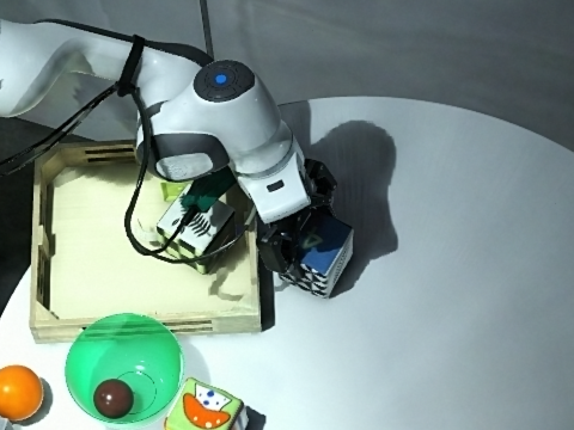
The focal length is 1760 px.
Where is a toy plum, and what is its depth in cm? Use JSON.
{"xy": [118, 398], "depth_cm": 224.3}
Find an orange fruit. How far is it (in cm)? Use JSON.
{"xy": [18, 386], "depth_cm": 224.3}
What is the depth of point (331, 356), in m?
2.301
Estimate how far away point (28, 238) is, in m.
3.294
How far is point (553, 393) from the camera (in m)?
2.248
